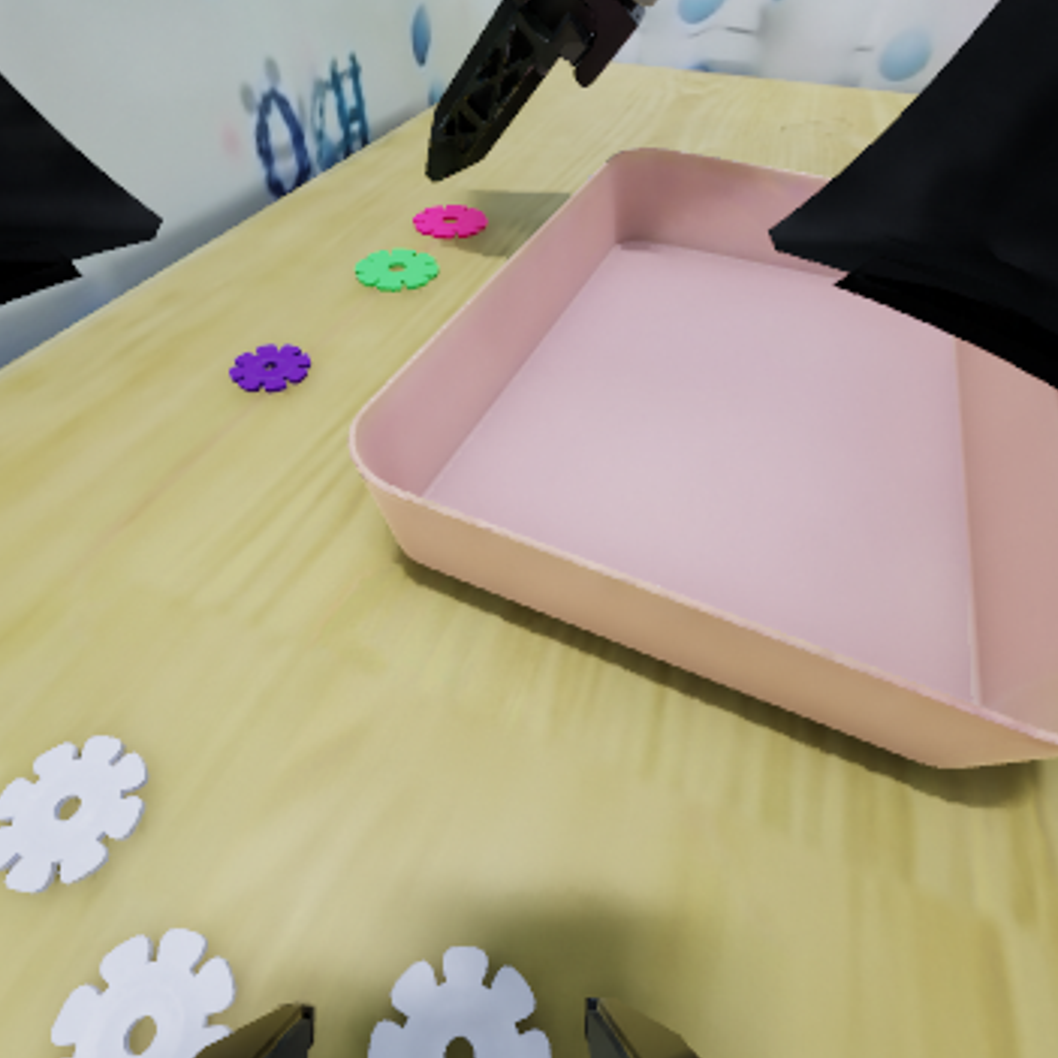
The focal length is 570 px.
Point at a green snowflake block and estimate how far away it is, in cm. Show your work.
Pixel: (423, 263)
Edges: (356, 269), (440, 269)
Size in the image = 440 − 356 = 84 px
Physical size ≈ 4.1 cm
Distance = focal length × physical size ÷ size in the image = 570 × 4.1 ÷ 84 = 27.8 cm
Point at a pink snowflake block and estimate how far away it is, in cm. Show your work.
Pixel: (465, 218)
Edges: (412, 221), (488, 221)
Size in the image = 488 − 412 = 76 px
Physical size ≈ 4.2 cm
Distance = focal length × physical size ÷ size in the image = 570 × 4.2 ÷ 76 = 31.5 cm
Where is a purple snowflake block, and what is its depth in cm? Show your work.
Pixel: (254, 372)
Edges: (229, 369), (307, 369)
Size in the image = 307 − 229 = 78 px
Physical size ≈ 3.1 cm
Distance = focal length × physical size ÷ size in the image = 570 × 3.1 ÷ 78 = 22.7 cm
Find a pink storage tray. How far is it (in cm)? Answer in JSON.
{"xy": [631, 360], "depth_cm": 23.4}
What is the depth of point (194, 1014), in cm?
10.3
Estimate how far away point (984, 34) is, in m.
0.011
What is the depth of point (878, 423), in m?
0.210
